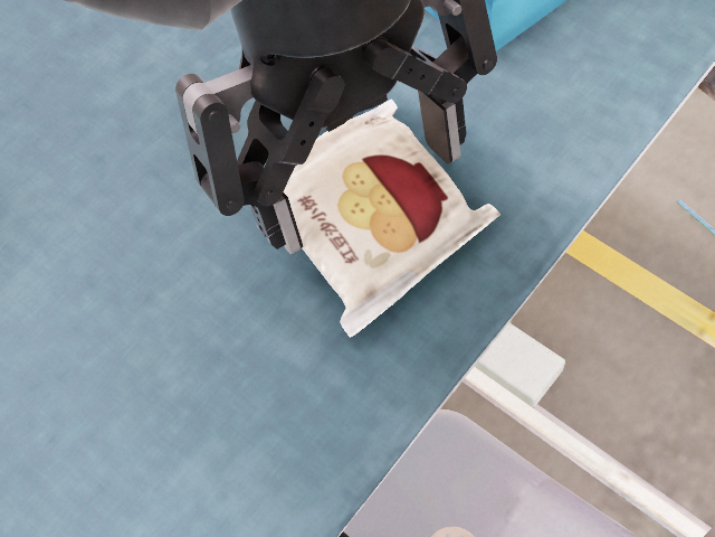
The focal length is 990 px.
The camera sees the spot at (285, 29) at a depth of 37 cm.
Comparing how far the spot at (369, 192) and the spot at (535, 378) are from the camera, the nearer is the spot at (369, 192).
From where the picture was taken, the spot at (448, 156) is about 49 cm away.
